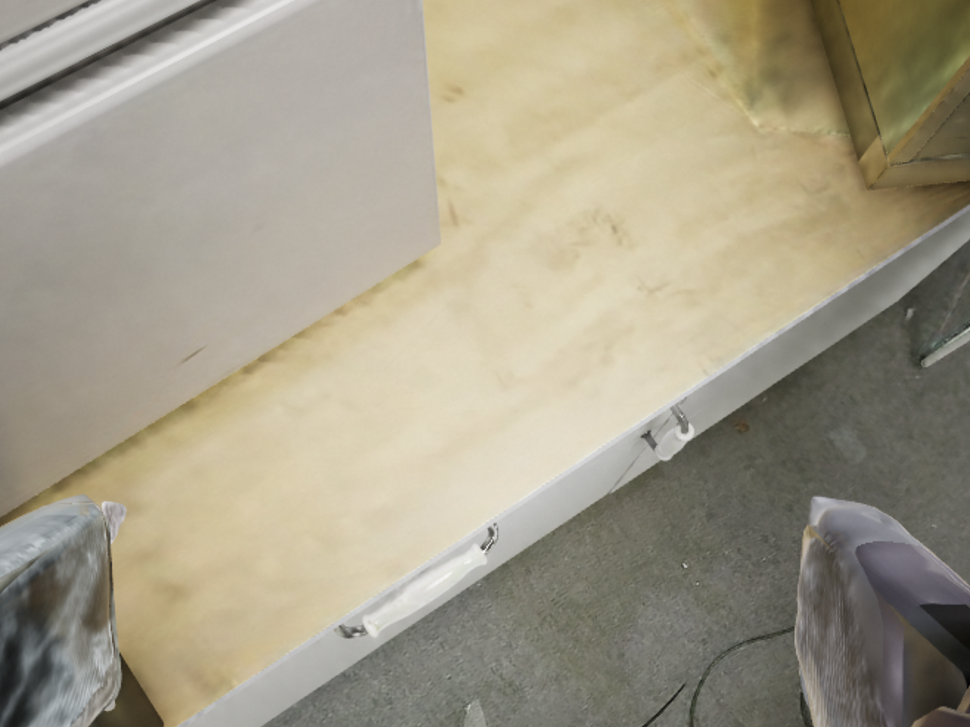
In the camera's picture, would you move the gripper up or down to point at point (394, 170)?
up
Give the two-axis move, ignoring depth, that centers the gripper on point (158, 123). Use mm. Positive means right and down.
[-129, -88]
Give the lateral move that would center the gripper on point (394, 170). Use mm. Count right as positive.
-61
